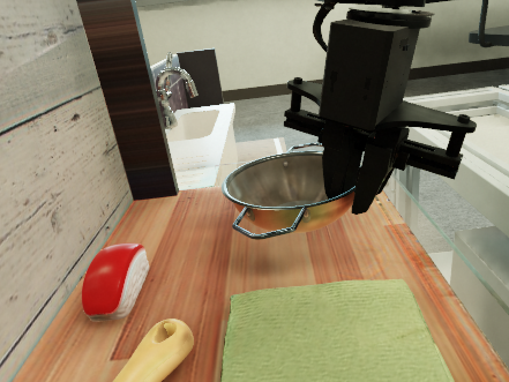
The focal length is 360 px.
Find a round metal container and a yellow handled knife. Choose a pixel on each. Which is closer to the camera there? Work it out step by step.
Round metal container: at (282, 204), depth ≈ 27.1 cm
Yellow handled knife: at (166, 356), depth ≈ 17.7 cm
Depths: 17.7 < 27.1
Answer: yellow handled knife
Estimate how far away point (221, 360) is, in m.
0.188
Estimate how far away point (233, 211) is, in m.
0.327
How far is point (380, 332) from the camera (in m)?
0.183
